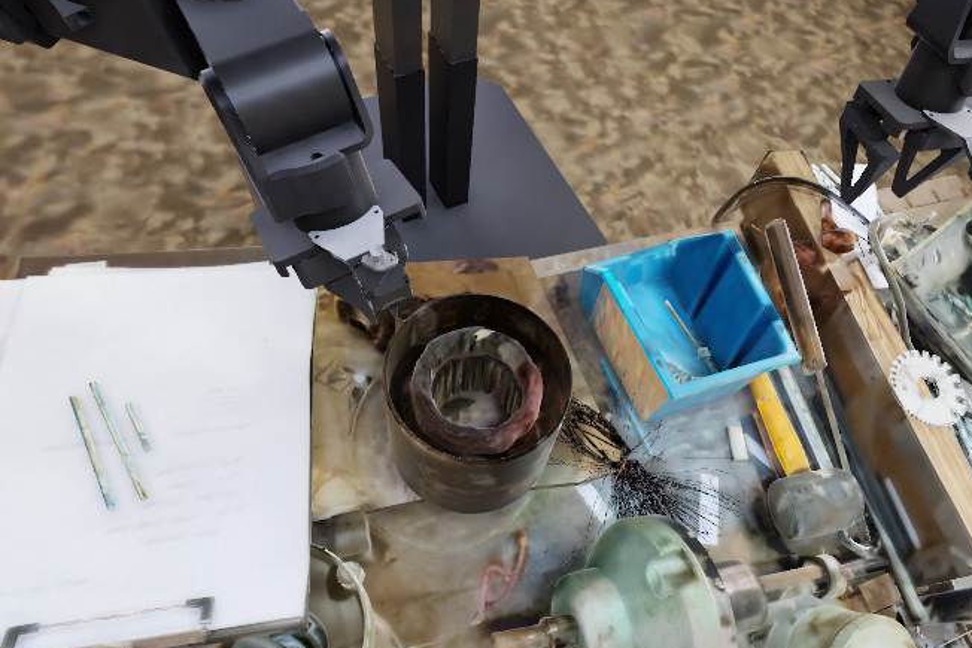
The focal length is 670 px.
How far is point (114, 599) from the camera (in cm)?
43.7
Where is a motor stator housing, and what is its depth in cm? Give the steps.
Location: (424, 337)
Opposite edges: (477, 293), (477, 513)
Size in pixels = 513 − 293 = 220 px
True size ≈ 19.3 cm
Distance = focal length × true size ÷ size in pixels = 670 × 19.3 ÷ 220 = 58.8 cm
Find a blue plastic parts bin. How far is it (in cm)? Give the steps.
Location: (708, 264)
Opposite edges: (608, 356), (760, 280)
Size in pixels = √((760 − 608)² + (356 − 280)²) = 170 px
True size ≈ 17.0 cm
Distance = focal length × true size ÷ size in pixels = 670 × 17.0 ÷ 170 = 67.0 cm
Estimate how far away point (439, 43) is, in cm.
107.8
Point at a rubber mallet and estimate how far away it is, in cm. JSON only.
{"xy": [822, 502], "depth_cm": 62.5}
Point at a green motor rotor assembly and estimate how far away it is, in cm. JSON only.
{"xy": [628, 633], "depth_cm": 47.6}
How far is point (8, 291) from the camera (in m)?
0.550
